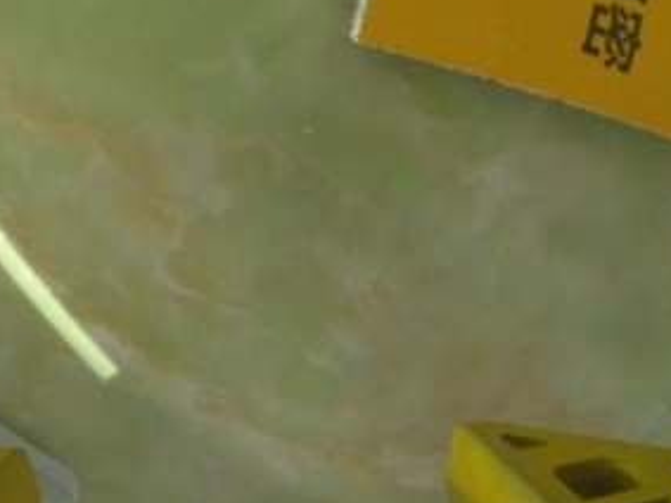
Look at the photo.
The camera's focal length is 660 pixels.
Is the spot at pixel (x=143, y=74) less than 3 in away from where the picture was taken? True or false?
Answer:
False
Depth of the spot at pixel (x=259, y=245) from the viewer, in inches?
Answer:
6.0 in
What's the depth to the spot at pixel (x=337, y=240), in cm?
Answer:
15.4 cm
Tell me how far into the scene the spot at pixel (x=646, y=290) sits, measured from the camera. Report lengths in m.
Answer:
0.169 m
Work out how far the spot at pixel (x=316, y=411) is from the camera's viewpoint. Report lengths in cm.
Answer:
17.0 cm
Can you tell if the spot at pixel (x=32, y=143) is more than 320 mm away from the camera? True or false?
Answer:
False
